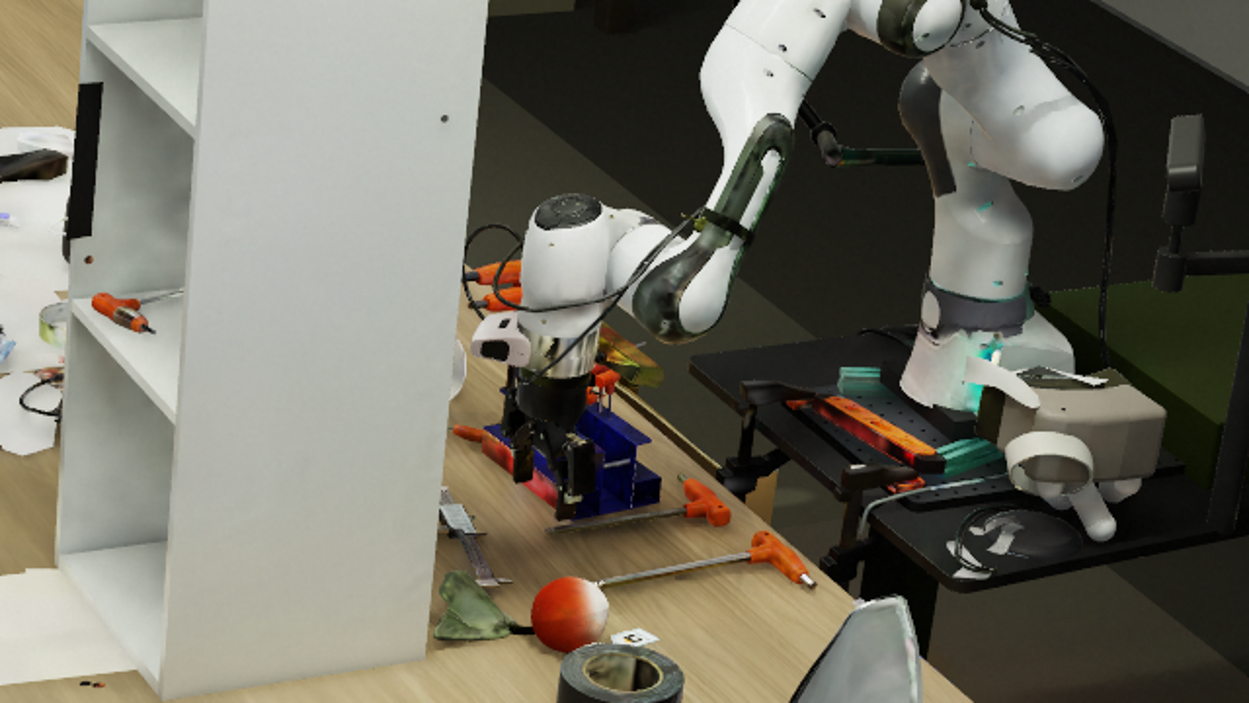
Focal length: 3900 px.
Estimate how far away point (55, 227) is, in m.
5.017
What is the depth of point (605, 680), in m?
4.026
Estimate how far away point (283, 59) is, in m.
3.695
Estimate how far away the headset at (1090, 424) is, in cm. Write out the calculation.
Real size ≈ 21.0 cm
Edge pixels: (974, 413), (1163, 431)
Apparent size = √((1163 - 974)² + (431 - 413)²) = 190 px
Depth = focal length · real size / apparent size = 3900 · 21.0 / 190 = 431.1 cm
